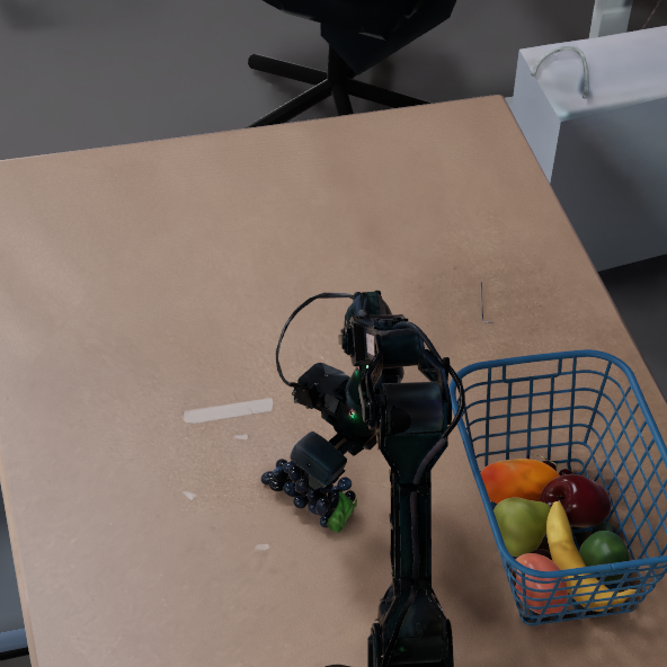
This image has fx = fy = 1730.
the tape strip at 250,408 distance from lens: 2.37 meters
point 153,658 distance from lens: 2.08 meters
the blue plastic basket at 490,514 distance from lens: 2.03 meters
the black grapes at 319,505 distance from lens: 2.20 meters
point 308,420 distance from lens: 2.36 meters
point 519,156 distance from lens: 2.78 meters
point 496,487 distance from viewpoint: 2.22 meters
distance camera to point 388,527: 2.23 meters
